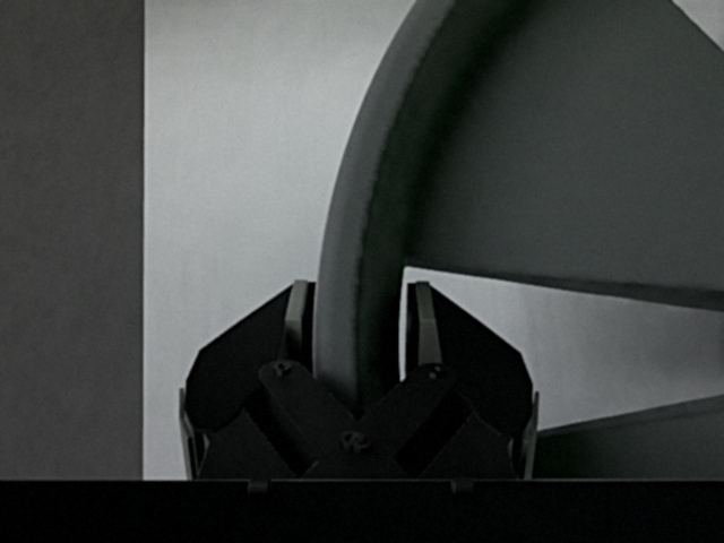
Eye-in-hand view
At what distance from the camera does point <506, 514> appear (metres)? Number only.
0.077
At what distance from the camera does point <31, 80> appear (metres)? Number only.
1.762
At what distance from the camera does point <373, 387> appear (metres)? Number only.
0.158
